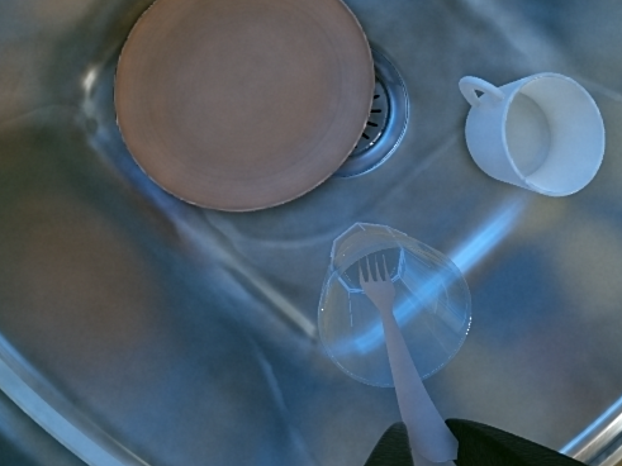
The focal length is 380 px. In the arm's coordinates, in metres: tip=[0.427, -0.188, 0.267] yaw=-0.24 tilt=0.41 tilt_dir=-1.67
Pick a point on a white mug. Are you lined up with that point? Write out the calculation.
White mug: at (520, 148)
Spot straight below the gripper: (364, 275)
Error right in the picture ≈ 0.132 m
Error up in the picture ≈ 0.106 m
Picture right, in the arm's axes = (cos(yaw), sin(yaw)) = (cos(-0.24), sin(-0.24)) = (0.971, -0.238)
Picture up, in the arm's axes = (-sin(yaw), cos(yaw)) = (0.238, 0.971)
Move = error right · picture right + error up · picture up = 0.132 · (0.971, -0.238) + 0.106 · (0.238, 0.971) = (0.153, 0.072) m
Goal = tip + move = (0.427, -0.188) + (0.153, 0.072) = (0.580, -0.116) m
Distance to move = √(0.153² + 0.072²) = 0.169 m
Lined up (within 0.02 m)? 0.169 ≥ 0.02, so no
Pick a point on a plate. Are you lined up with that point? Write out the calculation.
Plate: at (213, 88)
Spot straight below the gripper: (364, 275)
Error right in the picture ≈ -0.113 m
Error up in the picture ≈ 0.155 m
Picture right, in the arm's axes = (cos(yaw), sin(yaw)) = (cos(-0.24), sin(-0.24)) = (0.971, -0.238)
Picture up, in the arm's axes = (-sin(yaw), cos(yaw)) = (0.238, 0.971)
Move = error right · picture right + error up · picture up = -0.113 · (0.971, -0.238) + 0.155 · (0.238, 0.971) = (-0.073, 0.177) m
Goal = tip + move = (0.427, -0.188) + (-0.073, 0.177) = (0.354, -0.011) m
Distance to move = √((-0.073)² + 0.177²) = 0.191 m
Lined up (within 0.02 m)? 0.191 ≥ 0.02, so no
